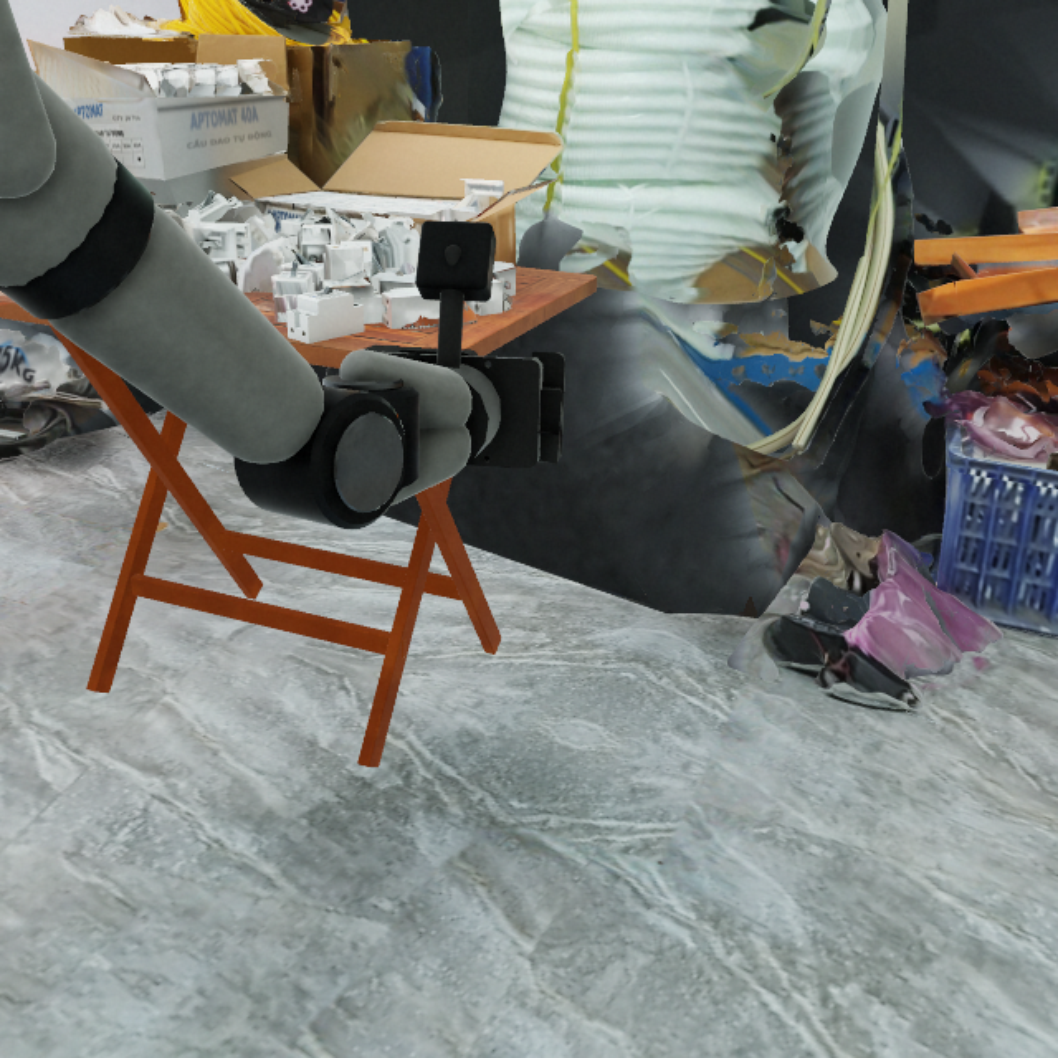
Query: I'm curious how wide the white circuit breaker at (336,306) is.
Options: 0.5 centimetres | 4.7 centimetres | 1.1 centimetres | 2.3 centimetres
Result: 4.7 centimetres
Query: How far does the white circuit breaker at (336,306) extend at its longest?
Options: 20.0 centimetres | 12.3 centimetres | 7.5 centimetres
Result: 7.5 centimetres
